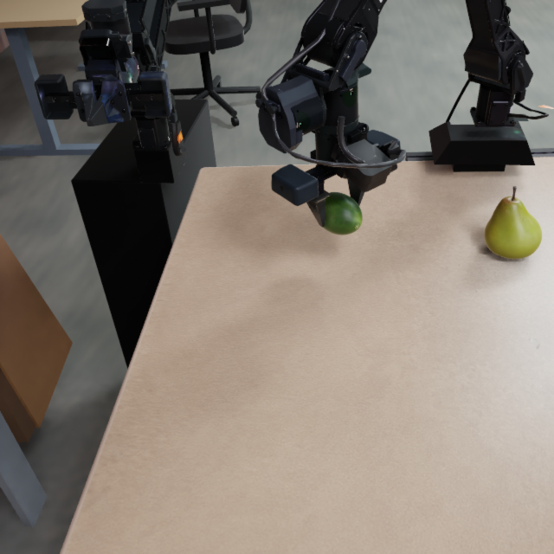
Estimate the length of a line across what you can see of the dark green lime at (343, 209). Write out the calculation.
Real span ≈ 5.9 cm
Edges: (342, 235), (344, 193)
Span in the image = sqrt((344 - 342)^2 + (235 - 193)^2) = 42 px
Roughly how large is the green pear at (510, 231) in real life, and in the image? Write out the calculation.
Real span ≈ 8.4 cm
Edges: (496, 207), (526, 257)
Span in the image = sqrt((526 - 496)^2 + (257 - 207)^2) = 58 px
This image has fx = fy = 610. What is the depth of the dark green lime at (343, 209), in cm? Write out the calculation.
Distance from the camera = focal length * real span / span in the image = 610 * 5.9 / 42 = 85.7 cm
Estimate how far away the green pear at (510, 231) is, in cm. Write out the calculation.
Distance from the camera = focal length * real span / span in the image = 610 * 8.4 / 58 = 88.3 cm
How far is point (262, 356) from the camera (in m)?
0.780
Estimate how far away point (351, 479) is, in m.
0.634
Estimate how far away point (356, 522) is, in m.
0.597
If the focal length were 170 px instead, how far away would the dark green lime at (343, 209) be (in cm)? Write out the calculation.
Distance from the camera = focal length * real span / span in the image = 170 * 5.9 / 42 = 23.9 cm
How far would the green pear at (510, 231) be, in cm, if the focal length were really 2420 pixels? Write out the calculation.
Distance from the camera = focal length * real span / span in the image = 2420 * 8.4 / 58 = 350.5 cm
